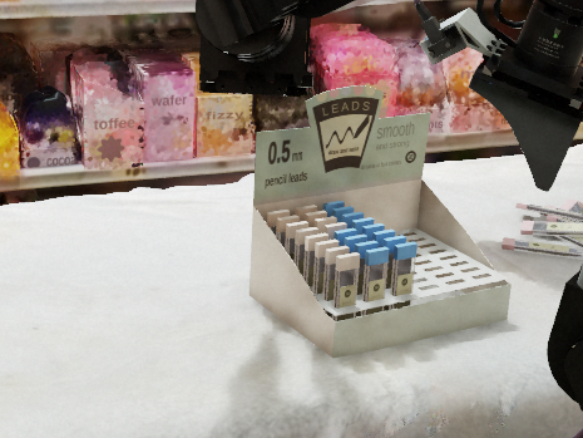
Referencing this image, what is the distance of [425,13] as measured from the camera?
44.12 inches

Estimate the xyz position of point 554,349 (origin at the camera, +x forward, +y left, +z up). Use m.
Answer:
(0.718, -0.147, -0.073)

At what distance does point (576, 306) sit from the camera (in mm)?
704

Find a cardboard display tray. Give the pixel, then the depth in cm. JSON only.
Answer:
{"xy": [394, 162], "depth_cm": 106.9}

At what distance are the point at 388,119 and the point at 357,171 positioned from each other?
4.9 cm

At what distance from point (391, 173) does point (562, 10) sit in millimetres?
201

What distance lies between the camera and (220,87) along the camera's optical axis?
895mm

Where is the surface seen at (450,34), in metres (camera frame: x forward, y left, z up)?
(1.128, -0.141, 0.163)

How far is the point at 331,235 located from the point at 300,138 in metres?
0.083

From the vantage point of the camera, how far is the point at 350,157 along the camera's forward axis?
1.042 metres

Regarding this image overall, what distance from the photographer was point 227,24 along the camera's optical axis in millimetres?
779

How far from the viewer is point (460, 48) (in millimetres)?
1131

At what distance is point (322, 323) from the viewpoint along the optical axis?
3.089 feet

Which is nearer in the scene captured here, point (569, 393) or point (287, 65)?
point (569, 393)

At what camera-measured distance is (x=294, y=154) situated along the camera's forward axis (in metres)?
1.010

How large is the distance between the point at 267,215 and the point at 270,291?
6.0 cm
